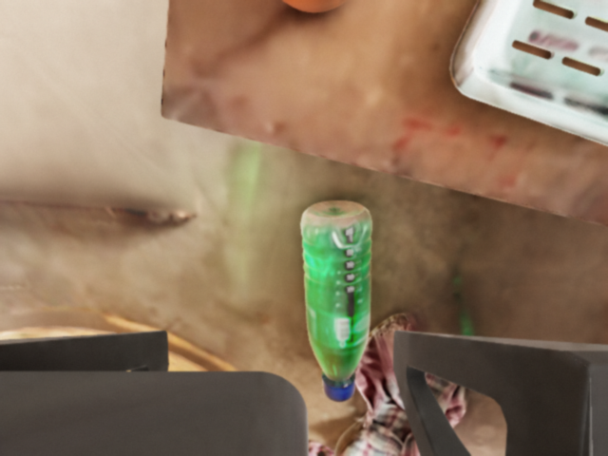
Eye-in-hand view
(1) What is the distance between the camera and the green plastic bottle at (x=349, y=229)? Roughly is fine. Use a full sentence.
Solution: From the lens, the green plastic bottle at (x=349, y=229) is about 22 centimeters away.
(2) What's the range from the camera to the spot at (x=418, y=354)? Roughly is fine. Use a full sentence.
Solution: The camera depth at the spot at (x=418, y=354) is 9 centimeters.
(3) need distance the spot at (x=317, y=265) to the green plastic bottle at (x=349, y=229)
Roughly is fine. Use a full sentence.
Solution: A straight line from the spot at (x=317, y=265) to the green plastic bottle at (x=349, y=229) would be 4 centimeters long.
